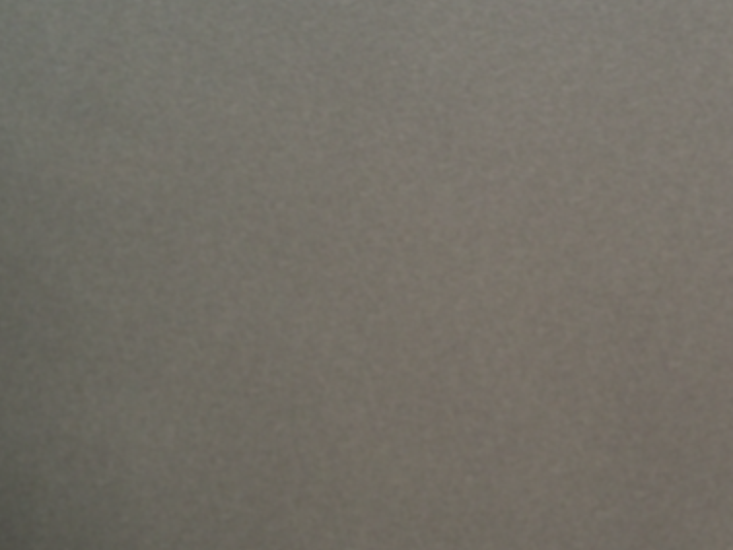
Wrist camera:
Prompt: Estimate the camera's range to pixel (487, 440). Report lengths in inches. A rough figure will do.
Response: I'd estimate 15 inches.

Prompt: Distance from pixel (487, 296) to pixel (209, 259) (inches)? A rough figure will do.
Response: 3 inches or so.

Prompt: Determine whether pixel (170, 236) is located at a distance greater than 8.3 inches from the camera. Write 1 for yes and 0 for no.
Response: 1

